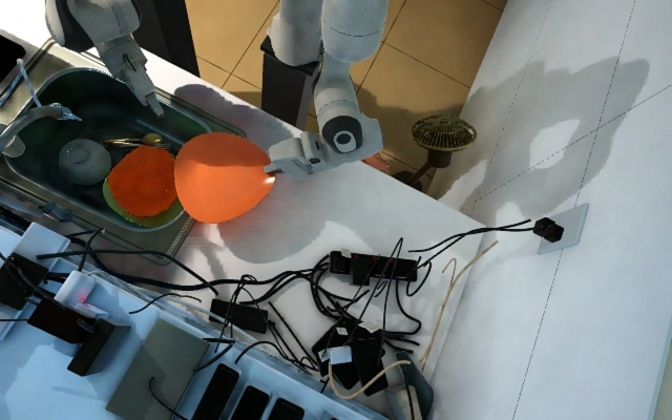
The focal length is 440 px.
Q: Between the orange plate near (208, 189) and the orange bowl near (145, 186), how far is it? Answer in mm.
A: Approximately 318 millimetres
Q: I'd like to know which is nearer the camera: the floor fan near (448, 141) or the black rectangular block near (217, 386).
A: The black rectangular block
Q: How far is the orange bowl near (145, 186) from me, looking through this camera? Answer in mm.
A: Approximately 1283 millimetres
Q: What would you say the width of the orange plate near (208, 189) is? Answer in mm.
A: Approximately 229 millimetres
